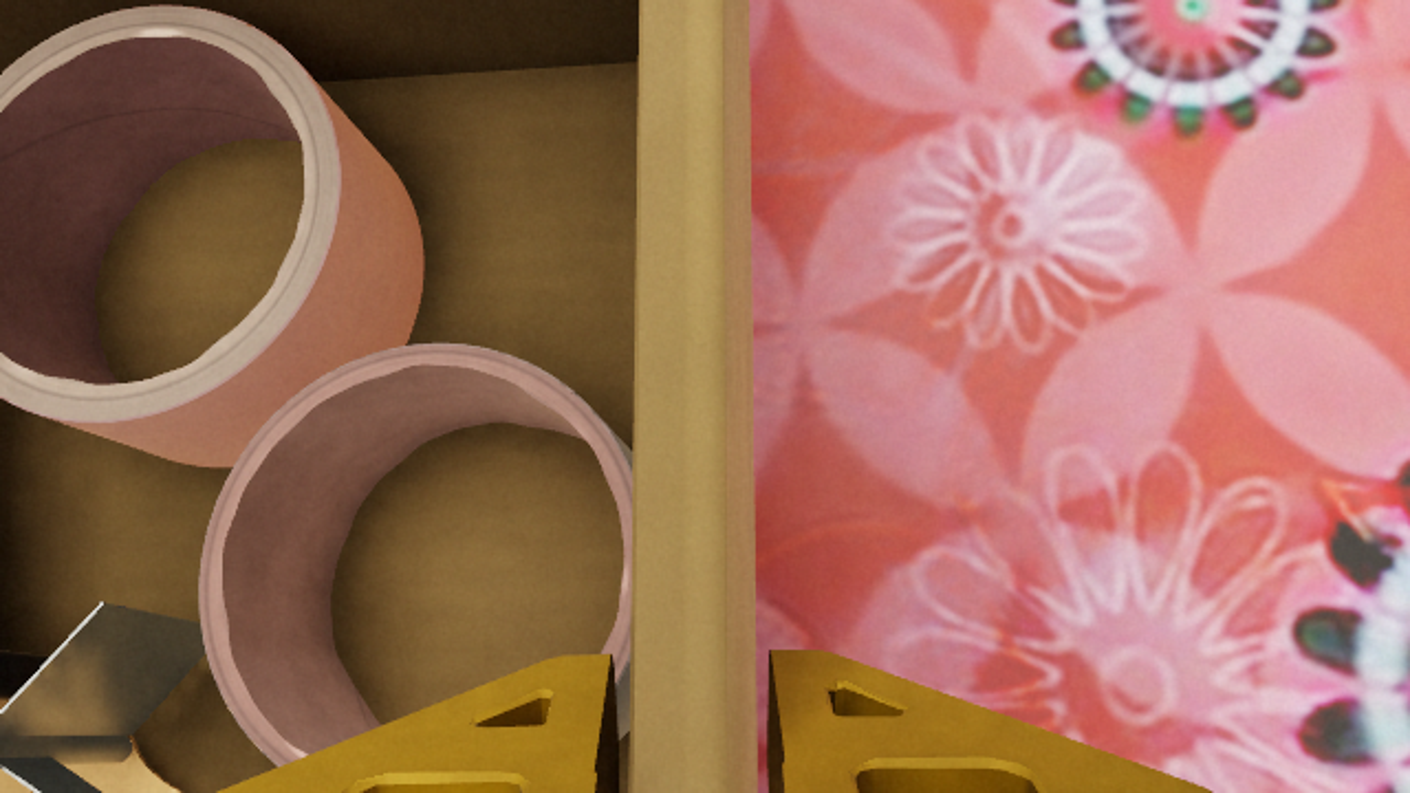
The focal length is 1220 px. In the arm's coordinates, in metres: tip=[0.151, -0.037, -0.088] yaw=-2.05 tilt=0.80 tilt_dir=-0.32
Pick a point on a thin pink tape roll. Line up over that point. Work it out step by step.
Thin pink tape roll: at (263, 668)
Spot straight below the gripper: (702, 689)
Error right in the image ≈ -0.102 m
Error up in the image ≈ 0.004 m
Image right, in the arm's axes = (cos(yaw), sin(yaw)) = (cos(-2.05), sin(-2.05)) = (-0.461, -0.887)
Image up, in the arm's axes = (-sin(yaw), cos(yaw)) = (0.887, -0.461)
Move = error right × image right + error up × image up = -0.102 × (-0.461, -0.887) + 0.004 × (0.887, -0.461) = (0.051, 0.089) m
Goal = tip + move = (0.151, -0.037) + (0.051, 0.089) = (0.202, 0.052) m
Distance to move = √(0.051² + 0.089²) = 0.103 m
Lined up to begin with (within 0.02 m)? 0.103 ≥ 0.02, so no
